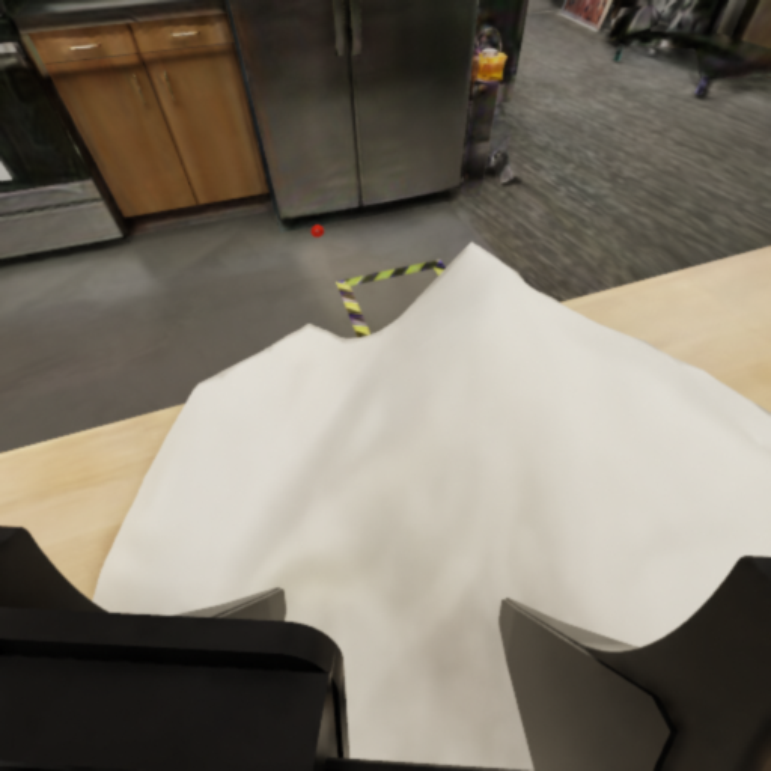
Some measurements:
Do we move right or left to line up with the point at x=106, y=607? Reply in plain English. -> Left!
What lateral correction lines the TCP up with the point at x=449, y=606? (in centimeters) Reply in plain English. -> Something like 2.2 cm to the right.
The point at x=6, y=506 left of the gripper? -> Yes
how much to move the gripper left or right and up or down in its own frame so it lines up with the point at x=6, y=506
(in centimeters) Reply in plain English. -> To center the point at x=6, y=506 on the tool axis, the gripper moves 20.5 cm to the left and 2.4 cm down.
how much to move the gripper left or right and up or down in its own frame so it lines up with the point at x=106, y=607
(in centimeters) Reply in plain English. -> Move 12.2 cm to the left and 3.4 cm down.
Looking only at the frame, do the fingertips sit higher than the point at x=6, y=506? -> No.
